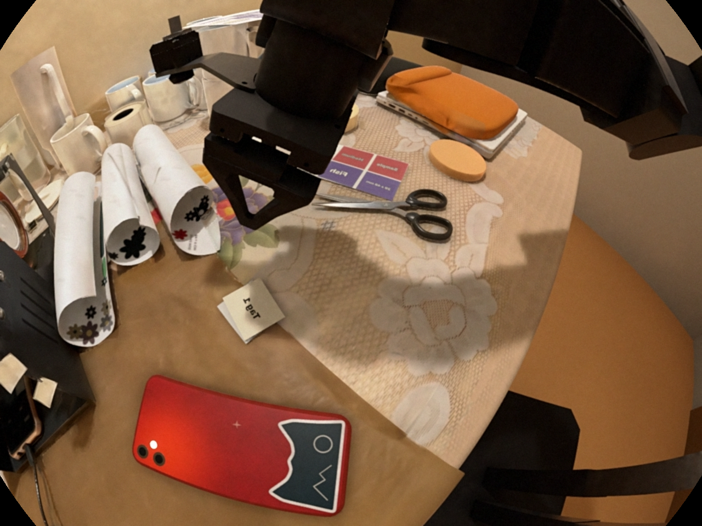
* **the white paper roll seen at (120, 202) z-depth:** 22.2cm
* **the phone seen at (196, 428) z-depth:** 15.8cm
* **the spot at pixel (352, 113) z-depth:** 39.2cm
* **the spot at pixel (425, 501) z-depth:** 15.0cm
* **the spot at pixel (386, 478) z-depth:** 16.1cm
